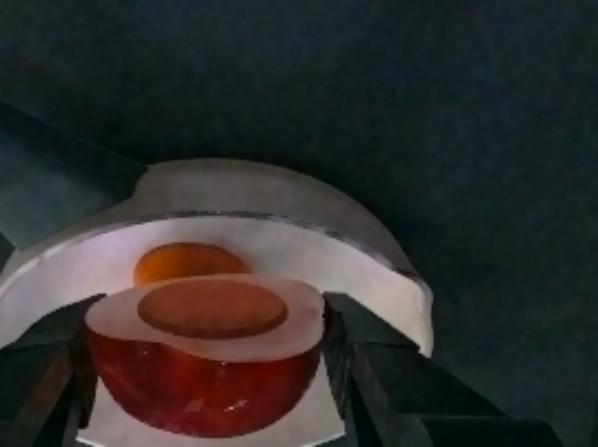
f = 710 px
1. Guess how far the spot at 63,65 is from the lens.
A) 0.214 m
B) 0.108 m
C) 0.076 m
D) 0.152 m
D
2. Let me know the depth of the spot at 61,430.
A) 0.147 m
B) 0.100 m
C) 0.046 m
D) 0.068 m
A
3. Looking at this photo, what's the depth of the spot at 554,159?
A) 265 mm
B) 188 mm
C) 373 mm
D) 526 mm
B
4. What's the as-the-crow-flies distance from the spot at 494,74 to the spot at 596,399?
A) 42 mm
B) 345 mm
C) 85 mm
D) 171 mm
D
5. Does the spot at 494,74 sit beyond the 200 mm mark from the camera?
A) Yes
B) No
B
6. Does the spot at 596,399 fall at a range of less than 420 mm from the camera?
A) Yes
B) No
A
